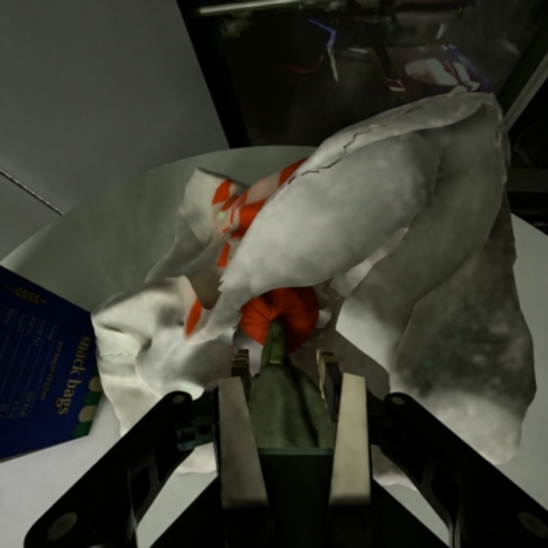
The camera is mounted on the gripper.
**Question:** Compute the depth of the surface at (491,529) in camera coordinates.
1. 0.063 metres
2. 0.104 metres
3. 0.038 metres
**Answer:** 1.

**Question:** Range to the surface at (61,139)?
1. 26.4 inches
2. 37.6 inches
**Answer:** 1.

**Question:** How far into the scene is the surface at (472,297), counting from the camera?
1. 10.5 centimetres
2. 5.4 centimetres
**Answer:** 1.

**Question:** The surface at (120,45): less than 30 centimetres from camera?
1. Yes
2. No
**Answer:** 2.

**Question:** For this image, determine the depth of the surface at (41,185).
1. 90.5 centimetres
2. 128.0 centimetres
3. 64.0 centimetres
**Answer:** 3.

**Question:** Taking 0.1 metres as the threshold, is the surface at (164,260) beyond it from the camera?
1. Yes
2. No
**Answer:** 1.

